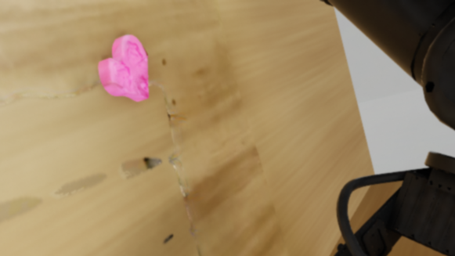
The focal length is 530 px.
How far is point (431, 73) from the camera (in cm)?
31.1
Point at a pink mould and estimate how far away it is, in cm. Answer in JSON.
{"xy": [130, 70], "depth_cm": 45.6}
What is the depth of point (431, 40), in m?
0.332
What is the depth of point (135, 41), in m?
0.470
